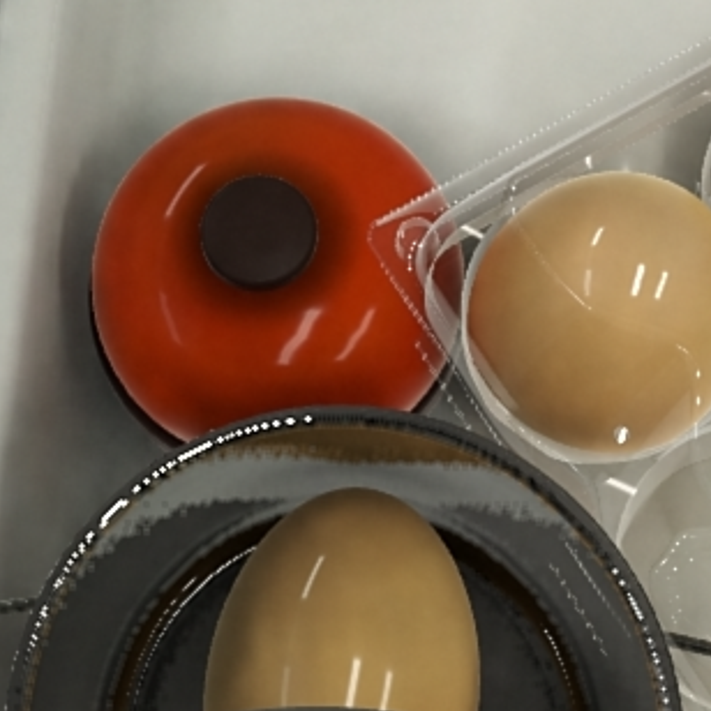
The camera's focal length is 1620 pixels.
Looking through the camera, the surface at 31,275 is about 11.3 inches away.
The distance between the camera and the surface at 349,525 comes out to 10.2 inches.
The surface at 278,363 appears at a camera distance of 10.6 inches.
